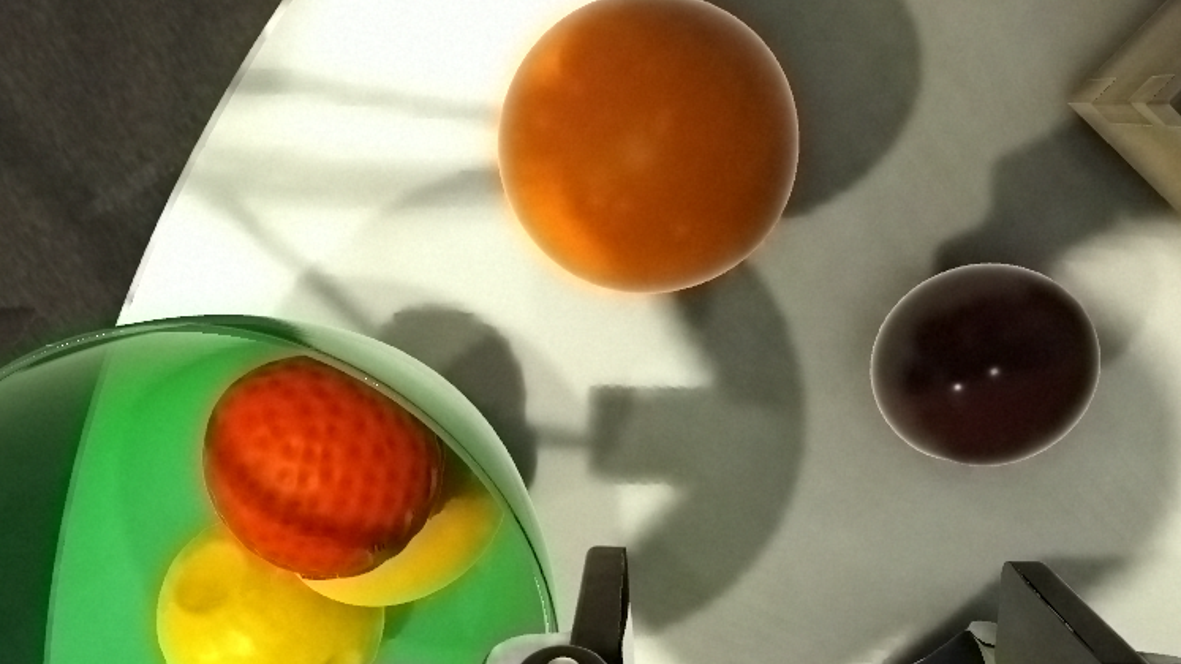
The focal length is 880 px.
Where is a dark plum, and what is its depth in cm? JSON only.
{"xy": [962, 370], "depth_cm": 21.2}
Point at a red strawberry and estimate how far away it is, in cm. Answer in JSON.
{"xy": [380, 470], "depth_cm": 17.6}
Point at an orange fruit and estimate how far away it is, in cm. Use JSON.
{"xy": [707, 125], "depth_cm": 18.0}
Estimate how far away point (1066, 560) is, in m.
0.28
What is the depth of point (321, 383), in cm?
17.7
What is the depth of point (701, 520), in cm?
27.6
